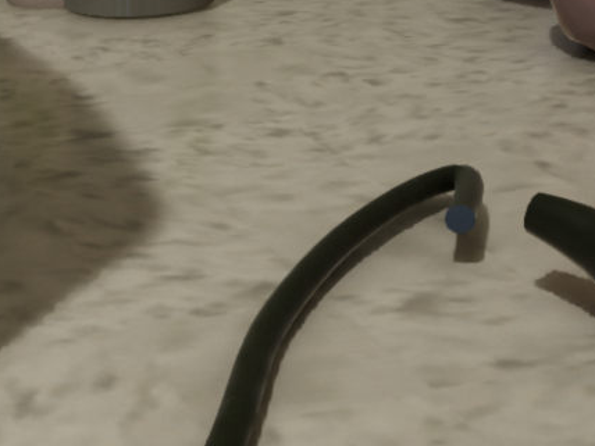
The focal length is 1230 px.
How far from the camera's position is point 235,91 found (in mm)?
434

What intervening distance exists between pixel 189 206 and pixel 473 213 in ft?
0.26

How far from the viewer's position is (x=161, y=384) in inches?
9.18

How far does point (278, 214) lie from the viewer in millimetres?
320

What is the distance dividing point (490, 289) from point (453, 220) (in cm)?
1.8

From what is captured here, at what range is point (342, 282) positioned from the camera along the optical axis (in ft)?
0.92

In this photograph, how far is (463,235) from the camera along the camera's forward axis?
1.012 feet

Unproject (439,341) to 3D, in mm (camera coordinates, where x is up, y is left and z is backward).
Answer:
(-24, -28, -254)

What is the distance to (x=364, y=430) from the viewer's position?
0.722ft

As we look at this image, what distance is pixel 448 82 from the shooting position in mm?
444

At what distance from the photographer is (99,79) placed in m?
0.45

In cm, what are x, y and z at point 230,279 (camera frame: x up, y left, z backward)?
(-1.3, 1.5, -28.0)

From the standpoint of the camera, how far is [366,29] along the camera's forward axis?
524 millimetres

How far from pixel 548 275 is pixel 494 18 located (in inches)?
10.84

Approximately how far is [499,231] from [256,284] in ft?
0.22

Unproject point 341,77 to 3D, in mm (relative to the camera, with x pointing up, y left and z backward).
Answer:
(52, -15, -452)
